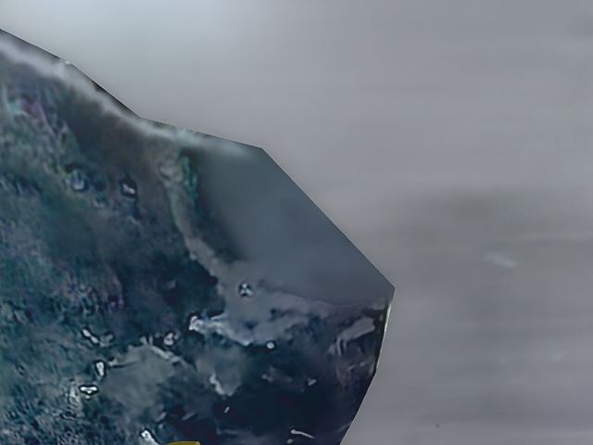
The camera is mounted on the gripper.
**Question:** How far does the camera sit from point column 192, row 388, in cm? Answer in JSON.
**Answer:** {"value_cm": 15.2}

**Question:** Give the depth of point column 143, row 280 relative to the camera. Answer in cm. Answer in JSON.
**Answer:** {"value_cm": 13.9}

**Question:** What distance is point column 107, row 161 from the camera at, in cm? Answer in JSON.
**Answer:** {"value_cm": 12.6}

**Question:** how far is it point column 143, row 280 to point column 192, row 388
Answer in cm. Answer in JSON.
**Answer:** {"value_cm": 5.0}

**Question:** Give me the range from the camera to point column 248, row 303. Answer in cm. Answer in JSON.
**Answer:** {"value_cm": 14.2}

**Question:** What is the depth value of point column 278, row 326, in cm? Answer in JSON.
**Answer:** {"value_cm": 14.5}

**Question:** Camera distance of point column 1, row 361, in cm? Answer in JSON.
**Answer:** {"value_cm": 14.7}

